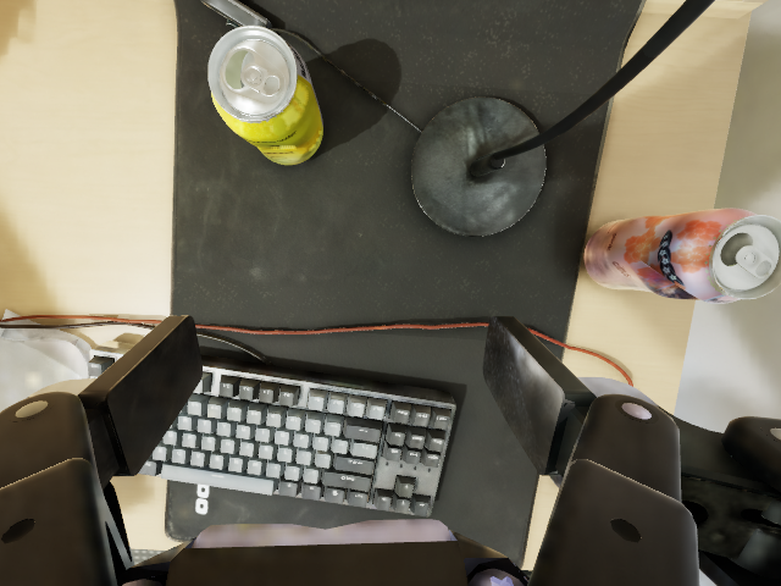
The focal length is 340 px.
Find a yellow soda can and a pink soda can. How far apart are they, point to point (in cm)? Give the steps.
Yellow soda can: pixel (254, 92), depth ≈ 20.9 cm
Pink soda can: pixel (705, 243), depth ≈ 22.4 cm
Gap across the image ≈ 30.4 cm
Depth gap = 22.4 - 20.9 = 1.5 cm
Straight-line distance = sqrt(gap across the image^2 + depth gap^2) = sqrt(30.4^2 + 1.5^2) = 30.4 cm
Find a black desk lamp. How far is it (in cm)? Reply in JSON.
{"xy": [458, 180], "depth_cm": 30.7}
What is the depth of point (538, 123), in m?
0.32
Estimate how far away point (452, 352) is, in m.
0.35
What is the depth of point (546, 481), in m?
0.37
